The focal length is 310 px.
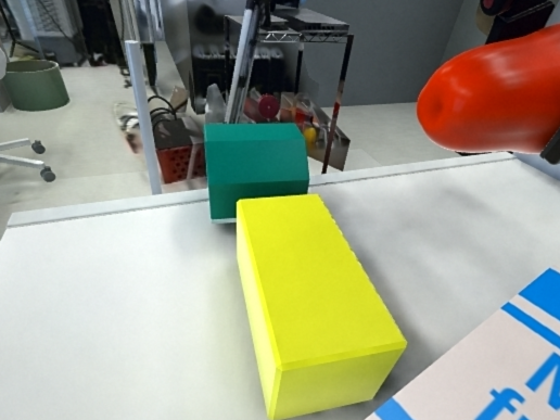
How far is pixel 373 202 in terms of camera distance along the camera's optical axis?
15.9 cm

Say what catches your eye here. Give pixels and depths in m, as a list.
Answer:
- red toy bell pepper [539,67]: 0.114 m
- yellow block [289,251]: 0.084 m

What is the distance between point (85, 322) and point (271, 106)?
1764 millimetres

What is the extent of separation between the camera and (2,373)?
78mm

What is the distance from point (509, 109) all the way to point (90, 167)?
6.450ft

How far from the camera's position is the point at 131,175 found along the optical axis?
1678mm

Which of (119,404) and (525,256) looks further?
(525,256)

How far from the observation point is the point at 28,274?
104mm

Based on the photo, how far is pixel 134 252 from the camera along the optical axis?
0.117 metres

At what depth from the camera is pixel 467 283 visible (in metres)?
0.119

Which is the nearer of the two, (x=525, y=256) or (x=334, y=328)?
(x=334, y=328)

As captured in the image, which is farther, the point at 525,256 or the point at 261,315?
the point at 525,256

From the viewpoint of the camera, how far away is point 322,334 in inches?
2.55

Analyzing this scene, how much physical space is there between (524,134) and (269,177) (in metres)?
0.099

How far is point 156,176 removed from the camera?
26.76 inches

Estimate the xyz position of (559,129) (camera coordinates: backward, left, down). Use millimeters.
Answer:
(-122, -104, -30)

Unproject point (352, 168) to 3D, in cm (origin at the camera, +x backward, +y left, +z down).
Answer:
(-194.1, -43.6, -24.6)

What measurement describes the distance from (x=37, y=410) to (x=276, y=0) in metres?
1.483
